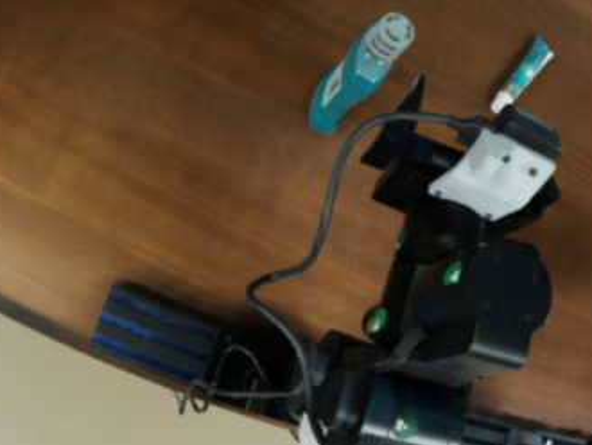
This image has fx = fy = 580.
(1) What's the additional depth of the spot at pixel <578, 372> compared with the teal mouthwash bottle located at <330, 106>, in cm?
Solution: 9.4
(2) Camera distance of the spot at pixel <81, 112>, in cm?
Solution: 53.0
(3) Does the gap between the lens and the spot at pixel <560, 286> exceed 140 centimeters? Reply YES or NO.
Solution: NO
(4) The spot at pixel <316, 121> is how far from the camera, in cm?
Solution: 56.3
